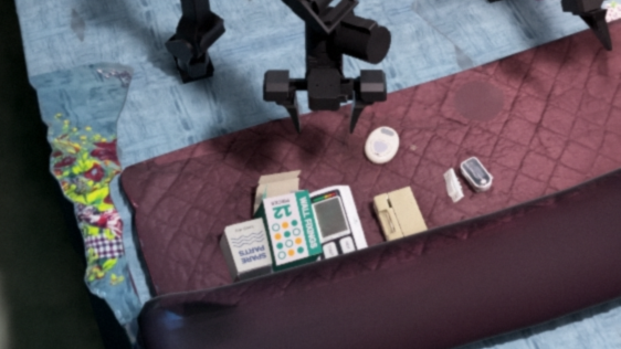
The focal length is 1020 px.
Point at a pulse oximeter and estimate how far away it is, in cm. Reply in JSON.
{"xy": [476, 172], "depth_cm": 171.6}
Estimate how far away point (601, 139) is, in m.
1.762
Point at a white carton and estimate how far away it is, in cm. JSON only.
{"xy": [243, 256], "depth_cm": 161.9}
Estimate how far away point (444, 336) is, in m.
1.505
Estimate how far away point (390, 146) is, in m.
1.778
